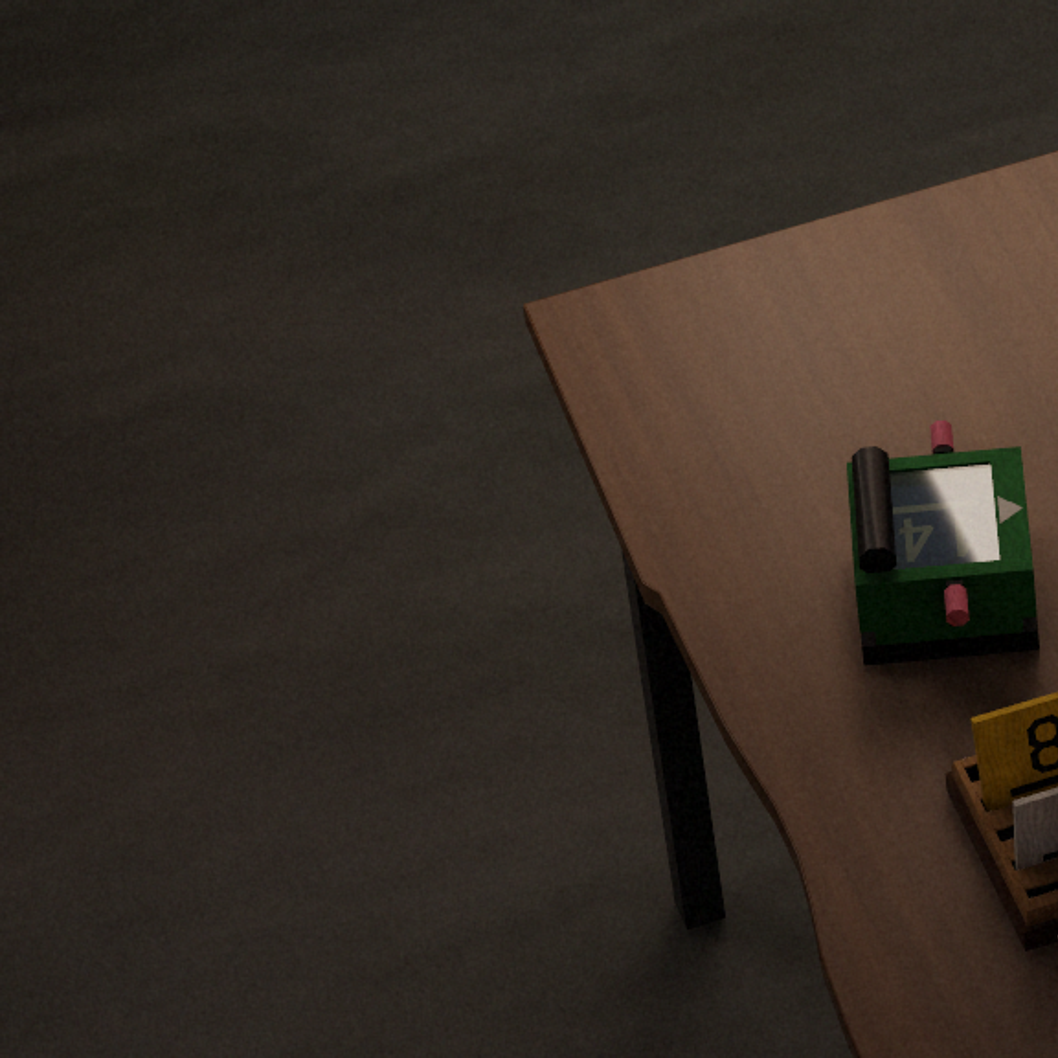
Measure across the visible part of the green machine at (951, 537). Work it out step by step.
Real span ~ 14.5 cm
Endpoints: (852, 547), (1028, 531)
Apparent span = sqrt((1028 - 852)**2 + (547 - 531)**2) = 177 px
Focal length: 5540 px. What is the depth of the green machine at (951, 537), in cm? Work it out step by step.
Depth = focal length * real span / apparent span = 5540 * 14.5 / 177 = 453.8 cm
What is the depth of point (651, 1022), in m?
5.248
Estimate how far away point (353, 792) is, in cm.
549.2
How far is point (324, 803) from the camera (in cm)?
548.3
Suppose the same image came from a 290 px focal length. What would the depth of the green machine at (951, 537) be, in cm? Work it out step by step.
Depth = focal length * real span / apparent span = 290 * 14.5 / 177 = 23.8 cm
